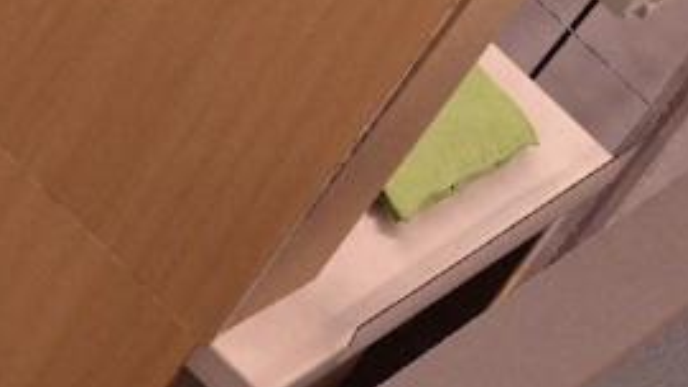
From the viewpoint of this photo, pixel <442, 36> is 8.3 ft away.
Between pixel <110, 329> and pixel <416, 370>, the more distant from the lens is pixel <110, 329>.
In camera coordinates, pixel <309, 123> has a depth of 8.5 ft.
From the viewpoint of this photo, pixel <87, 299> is 8.8 ft away.
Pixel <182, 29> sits 8.5 ft from the camera.
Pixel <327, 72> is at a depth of 8.4 ft.
